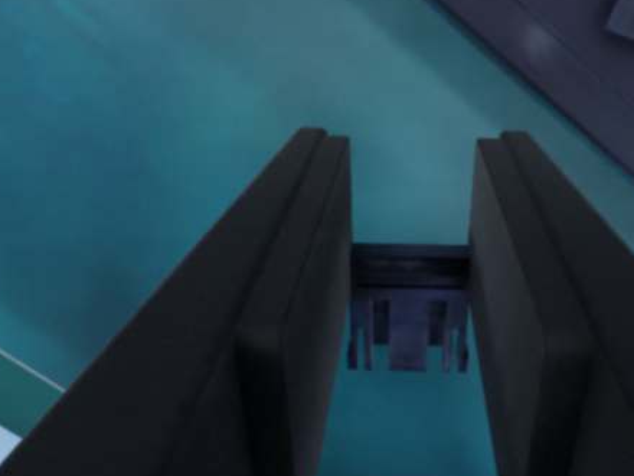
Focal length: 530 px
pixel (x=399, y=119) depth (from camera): 0.120 meters
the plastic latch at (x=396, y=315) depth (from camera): 0.077 meters
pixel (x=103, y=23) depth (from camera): 0.123 meters
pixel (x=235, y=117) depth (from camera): 0.126 meters
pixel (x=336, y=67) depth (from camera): 0.118 meters
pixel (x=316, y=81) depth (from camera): 0.120 meters
